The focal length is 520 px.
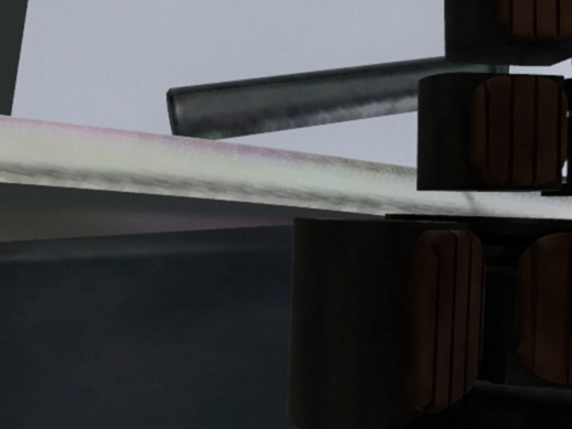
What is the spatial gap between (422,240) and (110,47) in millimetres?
87

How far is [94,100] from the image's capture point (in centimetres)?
11.3

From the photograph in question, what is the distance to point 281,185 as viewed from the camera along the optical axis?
93mm

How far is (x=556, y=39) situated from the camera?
0.092 metres

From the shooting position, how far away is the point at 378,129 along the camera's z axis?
13.9 cm

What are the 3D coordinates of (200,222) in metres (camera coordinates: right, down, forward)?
(-0.024, 0.002, 0.143)

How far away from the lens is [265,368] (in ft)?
0.338

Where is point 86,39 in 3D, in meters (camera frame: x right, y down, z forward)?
(-0.041, -0.036, 0.107)

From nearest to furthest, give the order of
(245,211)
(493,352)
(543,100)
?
(493,352), (543,100), (245,211)

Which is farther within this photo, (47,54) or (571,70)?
(571,70)

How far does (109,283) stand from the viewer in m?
0.120

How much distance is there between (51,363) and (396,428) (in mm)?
75

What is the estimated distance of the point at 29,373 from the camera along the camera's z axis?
9.5 centimetres

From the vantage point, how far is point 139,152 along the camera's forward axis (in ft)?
0.274

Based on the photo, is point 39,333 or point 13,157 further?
point 39,333

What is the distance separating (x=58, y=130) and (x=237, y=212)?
0.229 feet

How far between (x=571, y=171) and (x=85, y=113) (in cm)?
10.0

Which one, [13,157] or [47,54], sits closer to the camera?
[13,157]

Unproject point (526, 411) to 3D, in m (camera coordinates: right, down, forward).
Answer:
(0.030, 0.025, 0.066)

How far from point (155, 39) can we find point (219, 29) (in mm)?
14

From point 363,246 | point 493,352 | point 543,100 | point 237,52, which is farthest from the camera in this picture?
point 237,52

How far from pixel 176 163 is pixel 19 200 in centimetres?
6.2

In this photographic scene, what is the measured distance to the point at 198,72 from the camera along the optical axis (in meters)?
0.117
